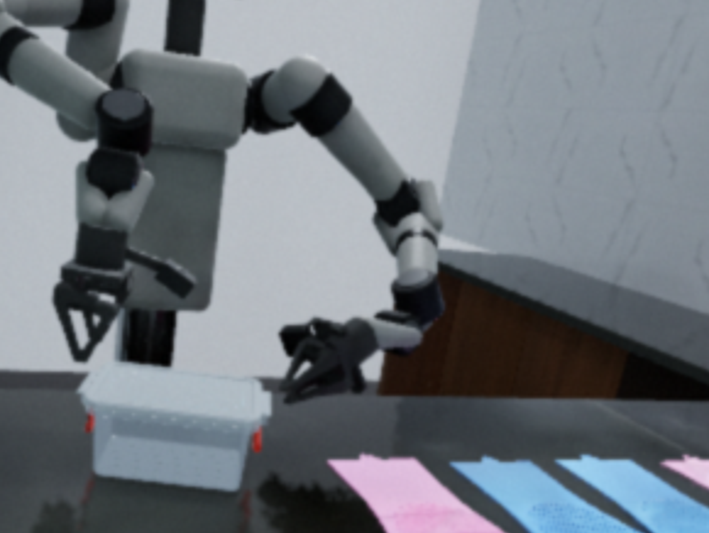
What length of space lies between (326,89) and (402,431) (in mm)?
527

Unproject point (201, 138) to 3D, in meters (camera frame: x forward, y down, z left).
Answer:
(1.210, -0.202, 0.244)

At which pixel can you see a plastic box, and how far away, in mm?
(133,436), 792 mm

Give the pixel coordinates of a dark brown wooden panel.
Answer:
(477, 353)

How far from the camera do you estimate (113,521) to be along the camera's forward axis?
2.332 ft

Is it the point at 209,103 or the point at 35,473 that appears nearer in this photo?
the point at 35,473

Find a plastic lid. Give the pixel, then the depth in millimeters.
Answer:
(123, 387), 828 millimeters

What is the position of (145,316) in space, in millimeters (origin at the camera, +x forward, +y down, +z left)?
(1387, 92, 393)

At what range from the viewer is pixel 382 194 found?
4.220 feet

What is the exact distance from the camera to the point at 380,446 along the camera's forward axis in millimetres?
1033

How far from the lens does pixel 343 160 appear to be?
1266 mm

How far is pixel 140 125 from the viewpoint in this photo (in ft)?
2.708

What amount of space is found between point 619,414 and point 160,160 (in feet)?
2.920

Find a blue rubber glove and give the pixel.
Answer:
(639, 497)

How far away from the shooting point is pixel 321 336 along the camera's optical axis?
99.1cm

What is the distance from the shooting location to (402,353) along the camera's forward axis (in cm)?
103.5

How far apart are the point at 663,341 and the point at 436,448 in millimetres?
1201

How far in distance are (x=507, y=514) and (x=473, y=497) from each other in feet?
0.153

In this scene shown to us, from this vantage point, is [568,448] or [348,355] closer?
[348,355]

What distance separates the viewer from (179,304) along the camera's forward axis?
4.188 feet

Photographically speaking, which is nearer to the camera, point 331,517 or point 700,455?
point 331,517
